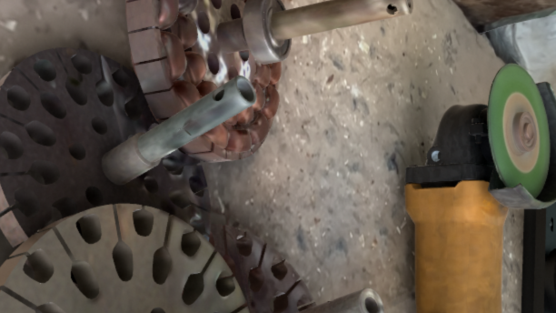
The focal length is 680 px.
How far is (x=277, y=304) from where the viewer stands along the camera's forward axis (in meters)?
0.416

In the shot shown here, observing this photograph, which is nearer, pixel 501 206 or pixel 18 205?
pixel 18 205

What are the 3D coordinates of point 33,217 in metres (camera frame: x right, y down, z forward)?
(-0.101, 0.025, 0.278)

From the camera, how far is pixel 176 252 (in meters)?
0.308

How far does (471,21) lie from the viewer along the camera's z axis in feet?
2.272

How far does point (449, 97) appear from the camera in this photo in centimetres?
64.5

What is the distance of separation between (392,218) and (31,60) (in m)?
0.332

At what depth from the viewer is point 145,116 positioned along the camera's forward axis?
36.3cm

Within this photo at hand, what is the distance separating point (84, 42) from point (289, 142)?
16.8 centimetres

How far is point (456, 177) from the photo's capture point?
0.523 m

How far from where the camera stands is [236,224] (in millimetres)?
430

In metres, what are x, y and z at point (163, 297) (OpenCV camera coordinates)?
(-0.050, 0.061, 0.297)

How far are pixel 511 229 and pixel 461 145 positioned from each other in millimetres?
217

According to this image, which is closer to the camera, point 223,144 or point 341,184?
point 223,144

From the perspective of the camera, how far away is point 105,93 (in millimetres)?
353

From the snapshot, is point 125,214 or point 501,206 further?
point 501,206

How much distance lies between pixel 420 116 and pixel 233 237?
0.266 metres

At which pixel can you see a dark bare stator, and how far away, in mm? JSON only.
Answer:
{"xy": [115, 151], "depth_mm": 318}

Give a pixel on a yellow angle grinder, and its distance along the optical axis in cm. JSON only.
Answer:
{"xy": [442, 204], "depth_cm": 52.7}
